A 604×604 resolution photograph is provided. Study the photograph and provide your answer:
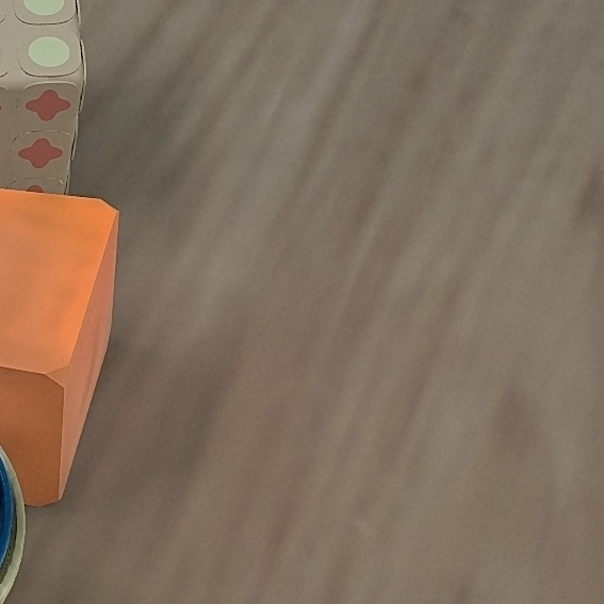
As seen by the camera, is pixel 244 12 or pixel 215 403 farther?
pixel 244 12

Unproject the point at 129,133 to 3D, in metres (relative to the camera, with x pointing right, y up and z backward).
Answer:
(-0.049, 0.048, -0.838)

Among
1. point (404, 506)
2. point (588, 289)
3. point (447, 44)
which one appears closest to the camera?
point (404, 506)

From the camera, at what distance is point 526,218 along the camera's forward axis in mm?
834

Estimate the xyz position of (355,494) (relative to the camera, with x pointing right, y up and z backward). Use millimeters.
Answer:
(14, -50, -768)

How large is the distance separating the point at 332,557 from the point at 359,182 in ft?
0.420

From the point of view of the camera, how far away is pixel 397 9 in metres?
0.880

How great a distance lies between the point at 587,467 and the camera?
782mm

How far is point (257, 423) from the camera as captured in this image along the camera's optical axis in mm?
779

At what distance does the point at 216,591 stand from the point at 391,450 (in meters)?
0.066

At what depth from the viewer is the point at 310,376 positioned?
2.595 ft

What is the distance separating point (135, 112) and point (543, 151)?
11.8 centimetres

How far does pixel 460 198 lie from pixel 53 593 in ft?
0.580

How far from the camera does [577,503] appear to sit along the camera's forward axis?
77.4cm

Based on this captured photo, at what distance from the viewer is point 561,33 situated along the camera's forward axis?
2.891 feet

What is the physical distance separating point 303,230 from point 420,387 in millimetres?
61

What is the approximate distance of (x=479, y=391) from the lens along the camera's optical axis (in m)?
0.794

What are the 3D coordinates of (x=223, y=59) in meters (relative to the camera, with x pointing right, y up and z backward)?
(-0.023, 0.071, -0.860)

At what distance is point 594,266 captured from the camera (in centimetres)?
82.6

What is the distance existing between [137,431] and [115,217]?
0.199 feet

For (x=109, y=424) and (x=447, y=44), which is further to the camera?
(x=447, y=44)

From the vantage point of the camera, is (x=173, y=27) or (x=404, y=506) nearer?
(x=404, y=506)

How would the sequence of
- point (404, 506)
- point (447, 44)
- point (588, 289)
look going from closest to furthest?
point (404, 506) < point (588, 289) < point (447, 44)
